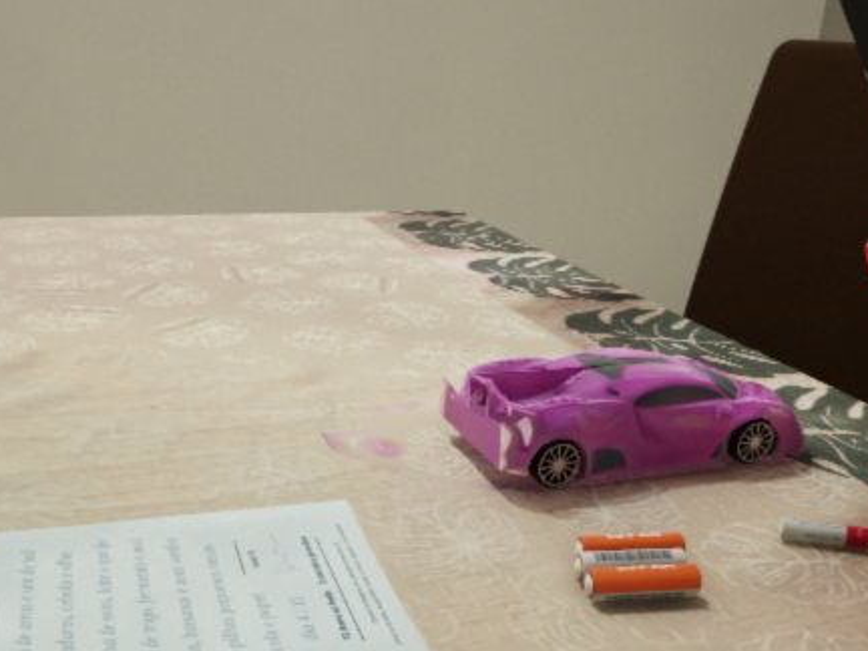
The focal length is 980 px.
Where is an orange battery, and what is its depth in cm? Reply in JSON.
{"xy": [595, 581], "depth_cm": 41.8}
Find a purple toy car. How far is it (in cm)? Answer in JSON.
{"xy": [668, 406], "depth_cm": 54.4}
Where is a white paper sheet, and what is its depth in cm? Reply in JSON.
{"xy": [125, 605], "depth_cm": 40.2}
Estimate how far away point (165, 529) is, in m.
0.462
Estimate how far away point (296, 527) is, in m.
0.470
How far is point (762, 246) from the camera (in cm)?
113.4
